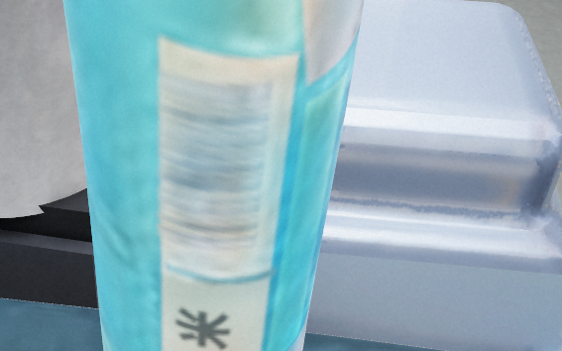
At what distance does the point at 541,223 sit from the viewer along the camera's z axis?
0.558 meters

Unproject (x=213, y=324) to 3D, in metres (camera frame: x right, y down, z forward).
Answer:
(-0.012, 0.026, 0.137)

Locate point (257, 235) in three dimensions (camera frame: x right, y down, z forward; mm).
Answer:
(-4, 10, 126)

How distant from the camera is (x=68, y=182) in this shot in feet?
1.443

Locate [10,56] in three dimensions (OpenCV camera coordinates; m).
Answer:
(-0.137, -0.061, 0.387)

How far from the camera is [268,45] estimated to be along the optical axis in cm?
10.4

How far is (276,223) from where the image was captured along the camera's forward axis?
0.126 metres

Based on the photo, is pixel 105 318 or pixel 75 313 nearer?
pixel 105 318

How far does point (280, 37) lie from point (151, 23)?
0.017 meters

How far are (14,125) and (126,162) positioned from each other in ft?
1.037

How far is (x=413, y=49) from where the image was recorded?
58.8 centimetres

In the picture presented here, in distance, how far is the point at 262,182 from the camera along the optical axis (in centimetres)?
11.9

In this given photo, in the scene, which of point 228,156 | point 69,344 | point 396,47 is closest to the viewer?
point 228,156

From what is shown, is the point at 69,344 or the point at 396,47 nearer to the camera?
the point at 69,344

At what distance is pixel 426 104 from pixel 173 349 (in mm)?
413

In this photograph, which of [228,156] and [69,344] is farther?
[69,344]

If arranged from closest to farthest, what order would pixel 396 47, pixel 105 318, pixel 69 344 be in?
pixel 105 318, pixel 69 344, pixel 396 47

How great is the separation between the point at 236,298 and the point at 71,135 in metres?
0.318

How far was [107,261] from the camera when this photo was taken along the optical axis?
0.137 meters

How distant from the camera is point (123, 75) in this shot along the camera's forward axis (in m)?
0.106

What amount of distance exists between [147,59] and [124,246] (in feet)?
0.127

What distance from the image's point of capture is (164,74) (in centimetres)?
10.4
